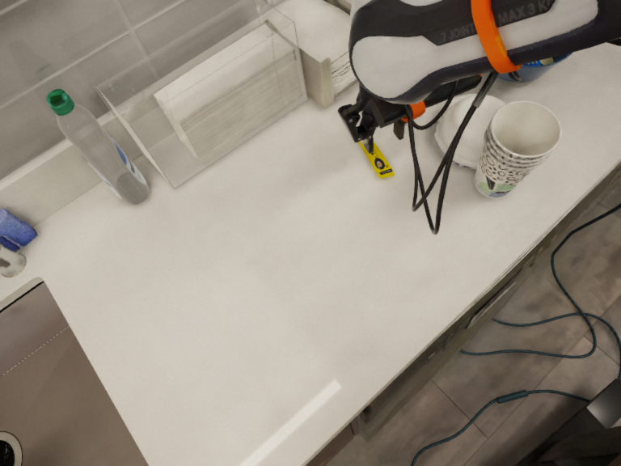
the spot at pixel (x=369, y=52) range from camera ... 392 mm
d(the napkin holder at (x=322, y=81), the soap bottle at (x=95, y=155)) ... 386 mm
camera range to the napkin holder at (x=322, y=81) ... 764 mm
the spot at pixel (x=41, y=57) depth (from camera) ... 618 mm
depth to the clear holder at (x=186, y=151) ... 736 mm
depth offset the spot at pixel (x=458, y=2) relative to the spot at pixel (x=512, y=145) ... -346 mm
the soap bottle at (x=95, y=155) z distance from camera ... 649 mm
